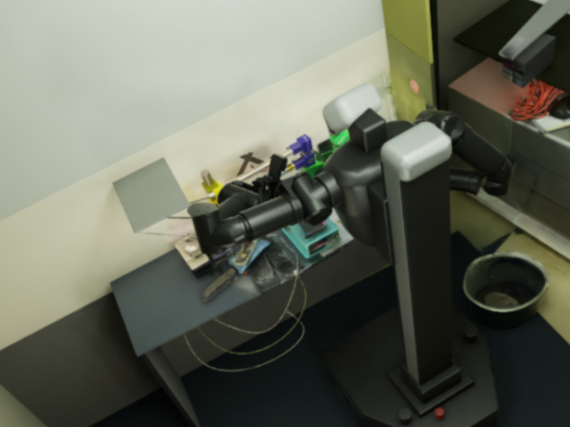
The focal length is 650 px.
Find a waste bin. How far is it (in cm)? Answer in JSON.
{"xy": [490, 275], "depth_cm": 298.1}
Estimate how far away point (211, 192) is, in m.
2.296
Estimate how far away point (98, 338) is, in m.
2.732
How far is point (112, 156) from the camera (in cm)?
219.3
